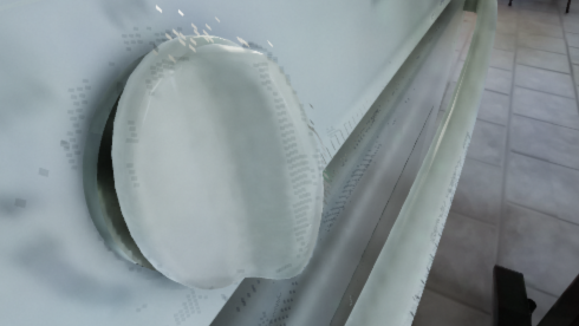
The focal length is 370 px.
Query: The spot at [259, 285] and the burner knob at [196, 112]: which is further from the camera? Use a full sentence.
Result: Checking the spot at [259, 285] against the burner knob at [196, 112], the farther from the camera turns out to be the spot at [259, 285].
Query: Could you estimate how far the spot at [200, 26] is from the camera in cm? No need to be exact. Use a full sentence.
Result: Seen from the camera, the spot at [200, 26] lies at a depth of 8 cm.
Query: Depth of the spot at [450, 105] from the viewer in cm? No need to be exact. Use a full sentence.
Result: The depth of the spot at [450, 105] is 22 cm.
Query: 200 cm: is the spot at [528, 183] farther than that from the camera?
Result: no
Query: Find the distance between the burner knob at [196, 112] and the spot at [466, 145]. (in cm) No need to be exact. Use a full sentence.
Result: Measured point to point, the burner knob at [196, 112] and the spot at [466, 145] are 17 cm apart.
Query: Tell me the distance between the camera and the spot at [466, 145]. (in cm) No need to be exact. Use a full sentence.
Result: The camera sees the spot at [466, 145] at a depth of 19 cm.
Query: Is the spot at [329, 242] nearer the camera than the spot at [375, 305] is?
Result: no
